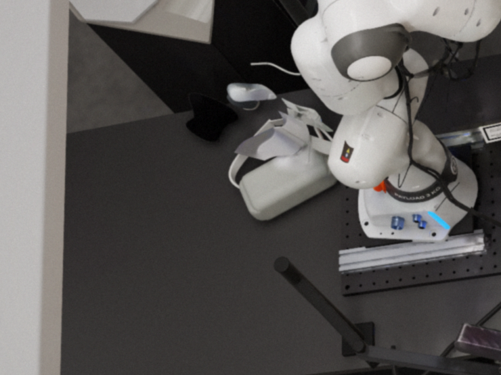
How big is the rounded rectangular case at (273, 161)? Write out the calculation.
Real size ≈ 21.3 cm
Opposite edges: (234, 186), (329, 128)
Size in the image = sqrt((329 - 234)^2 + (186 - 128)^2) = 111 px
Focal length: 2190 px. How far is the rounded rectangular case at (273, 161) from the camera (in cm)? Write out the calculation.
Depth = focal length * real size / size in the image = 2190 * 21.3 / 111 = 420.2 cm
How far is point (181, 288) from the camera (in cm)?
409.8
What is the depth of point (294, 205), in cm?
406.3
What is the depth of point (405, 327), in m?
3.886
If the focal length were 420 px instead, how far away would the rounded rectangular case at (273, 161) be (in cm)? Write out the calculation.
Depth = focal length * real size / size in the image = 420 * 21.3 / 111 = 80.6 cm
